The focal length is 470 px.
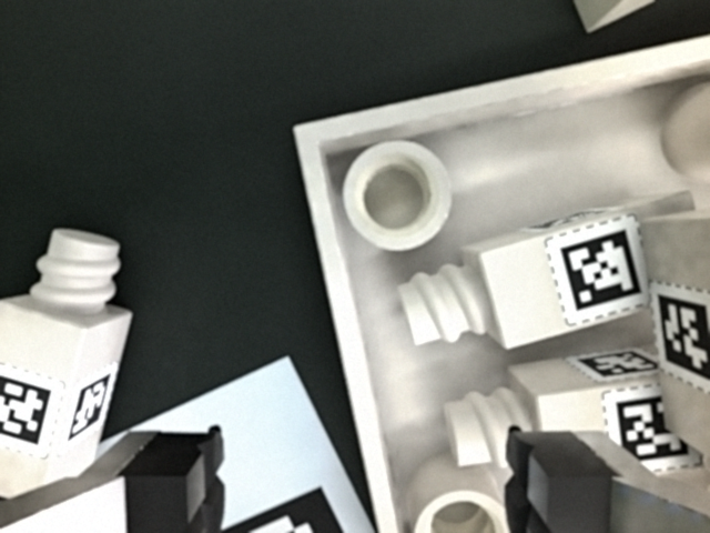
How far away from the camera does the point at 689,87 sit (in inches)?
6.29

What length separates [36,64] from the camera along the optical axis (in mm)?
173

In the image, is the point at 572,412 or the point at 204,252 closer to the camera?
the point at 572,412

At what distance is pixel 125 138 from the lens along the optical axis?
0.572 ft

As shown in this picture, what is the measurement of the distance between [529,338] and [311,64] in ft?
0.390

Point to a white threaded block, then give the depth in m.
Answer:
(556, 282), 0.137 m

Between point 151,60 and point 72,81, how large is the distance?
0.030 meters

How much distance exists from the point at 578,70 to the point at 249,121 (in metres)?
0.109

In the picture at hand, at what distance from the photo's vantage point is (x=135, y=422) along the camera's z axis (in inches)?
7.23

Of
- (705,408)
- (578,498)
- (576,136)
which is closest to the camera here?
(578,498)

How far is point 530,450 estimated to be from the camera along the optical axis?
7.1 cm

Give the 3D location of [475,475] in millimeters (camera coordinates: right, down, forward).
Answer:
(40, 70, 158)

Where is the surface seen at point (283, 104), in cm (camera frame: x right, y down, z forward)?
(-2.6, -5.8, 17.1)

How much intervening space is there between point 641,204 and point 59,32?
204 millimetres

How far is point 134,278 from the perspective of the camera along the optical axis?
0.586ft

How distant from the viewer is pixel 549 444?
0.071 metres

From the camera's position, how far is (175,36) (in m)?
0.170

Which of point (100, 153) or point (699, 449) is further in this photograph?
point (100, 153)
